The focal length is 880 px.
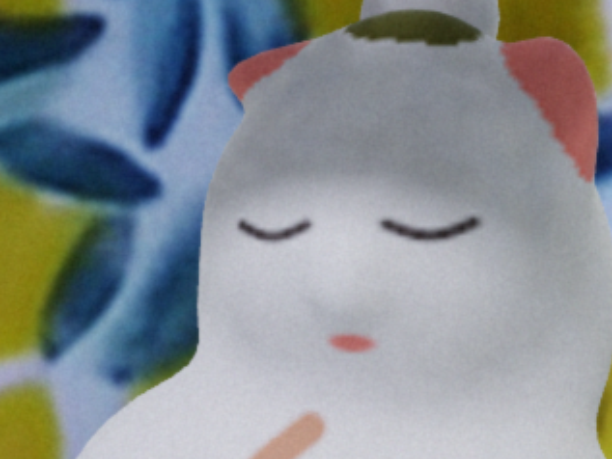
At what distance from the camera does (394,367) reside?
0.106 meters

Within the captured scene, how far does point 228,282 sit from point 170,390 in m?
0.020

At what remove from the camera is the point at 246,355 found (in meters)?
0.116

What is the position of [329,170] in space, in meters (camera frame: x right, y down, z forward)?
(0.003, -0.007, 0.103)

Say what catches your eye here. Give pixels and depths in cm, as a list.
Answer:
- tall white figurine (400, 355): 10.5 cm

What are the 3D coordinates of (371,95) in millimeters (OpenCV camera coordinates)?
(8, -16, 106)

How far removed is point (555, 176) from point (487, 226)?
0.040ft

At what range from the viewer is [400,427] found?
10.7 centimetres

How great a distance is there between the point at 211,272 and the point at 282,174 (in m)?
0.019

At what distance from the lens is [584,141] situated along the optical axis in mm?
110

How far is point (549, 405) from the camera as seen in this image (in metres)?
0.113

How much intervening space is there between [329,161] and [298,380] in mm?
28

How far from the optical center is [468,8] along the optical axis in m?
0.125

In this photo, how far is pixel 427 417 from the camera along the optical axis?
10.7 cm

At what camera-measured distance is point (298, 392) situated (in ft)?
0.361
